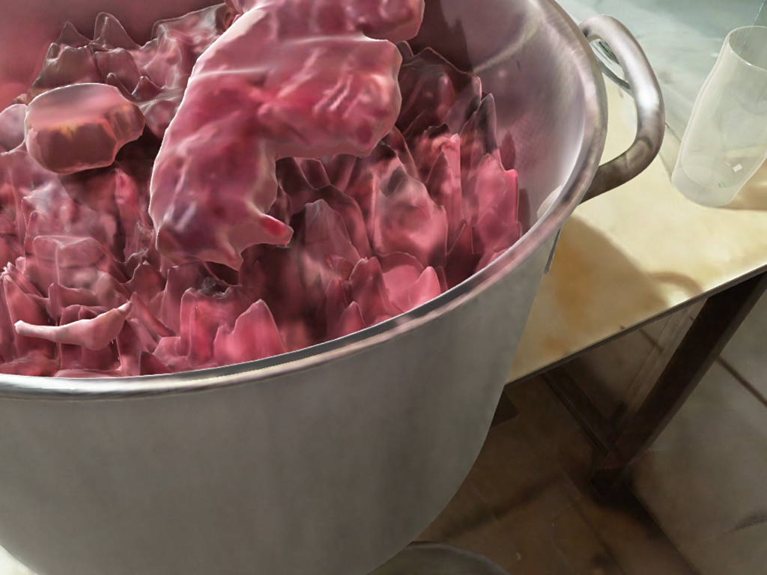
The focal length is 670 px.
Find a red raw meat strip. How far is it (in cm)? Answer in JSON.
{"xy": [228, 190], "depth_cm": 24.1}
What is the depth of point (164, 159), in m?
0.249
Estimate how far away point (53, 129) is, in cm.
29.4
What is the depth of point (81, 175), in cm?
32.4
